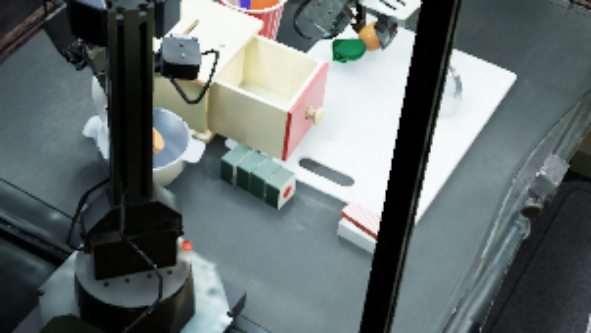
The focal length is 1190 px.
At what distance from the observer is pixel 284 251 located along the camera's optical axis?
1.47 m

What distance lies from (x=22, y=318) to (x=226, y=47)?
1.441ft

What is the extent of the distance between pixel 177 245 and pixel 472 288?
392mm

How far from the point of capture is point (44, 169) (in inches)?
60.29

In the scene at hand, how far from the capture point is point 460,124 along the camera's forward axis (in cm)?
164.5

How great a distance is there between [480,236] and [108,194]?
52.5 cm

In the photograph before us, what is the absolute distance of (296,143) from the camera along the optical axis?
157.8cm

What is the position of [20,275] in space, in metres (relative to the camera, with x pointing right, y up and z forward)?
(-0.324, -0.128, 1.409)

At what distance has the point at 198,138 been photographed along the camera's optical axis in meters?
1.58

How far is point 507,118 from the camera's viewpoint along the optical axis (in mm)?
1670

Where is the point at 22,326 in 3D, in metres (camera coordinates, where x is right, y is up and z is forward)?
(-0.298, -0.174, 1.308)

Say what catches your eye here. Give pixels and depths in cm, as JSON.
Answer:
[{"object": "toy carrot", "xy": [347, 49], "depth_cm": 168.4}, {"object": "sushi slice", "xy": [278, 192], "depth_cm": 149.0}]

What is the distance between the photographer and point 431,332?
139.5 centimetres

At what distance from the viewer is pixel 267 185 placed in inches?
58.82

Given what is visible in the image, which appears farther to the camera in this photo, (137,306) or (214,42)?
(214,42)

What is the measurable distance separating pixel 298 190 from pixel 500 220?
10.29 inches

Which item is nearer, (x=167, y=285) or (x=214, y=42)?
(x=167, y=285)

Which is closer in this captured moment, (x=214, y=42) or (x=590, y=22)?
(x=214, y=42)
